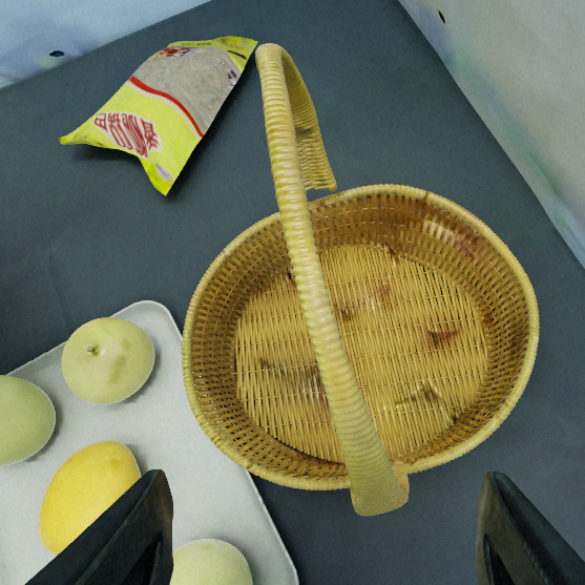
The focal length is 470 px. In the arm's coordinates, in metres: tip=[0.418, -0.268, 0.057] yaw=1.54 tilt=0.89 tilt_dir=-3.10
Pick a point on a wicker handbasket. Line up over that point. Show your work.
Wicker handbasket: at (352, 419)
Going straight down, the gripper lands at: (350, 481)
Gap right in the picture ≈ 0.003 m
Gap up in the picture ≈ 0.021 m
Picture right, in the arm's axes = (cos(yaw), sin(yaw)) = (cos(1.54), sin(1.54)) = (0.031, 1.000)
Picture up, in the arm's axes = (-sin(yaw), cos(yaw)) = (-1.000, 0.031)
Move = gap right · picture right + gap up · picture up = 0.003 · (0.031, 1.000) + 0.021 · (-1.000, 0.031) = (-0.021, 0.004) m
New position = tip + move = (0.418, -0.268) + (-0.021, 0.004) = (0.397, -0.264) m
Distance to move = √((-0.021)² + 0.004²) = 0.021 m
Lined up already (within 0.02 m)? 0.021 ≥ 0.02, so no
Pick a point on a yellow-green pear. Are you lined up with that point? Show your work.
Yellow-green pear: at (88, 361)
Going straight down, the gripper lands at: (350, 481)
Gap right in the picture ≈ -0.215 m
Gap up in the picture ≈ 0.082 m
Picture right, in the arm's axes = (cos(yaw), sin(yaw)) = (cos(1.54), sin(1.54)) = (0.031, 1.000)
Picture up, in the arm's axes = (-sin(yaw), cos(yaw)) = (-1.000, 0.031)
Move = gap right · picture right + gap up · picture up = -0.215 · (0.031, 1.000) + 0.082 · (-1.000, 0.031) = (-0.089, -0.212) m
New position = tip + move = (0.418, -0.268) + (-0.089, -0.212) = (0.329, -0.480) m
Distance to move = √((-0.089)² + (-0.212)²) = 0.230 m
Lined up (within 0.02 m)? 0.230 ≥ 0.02, so no
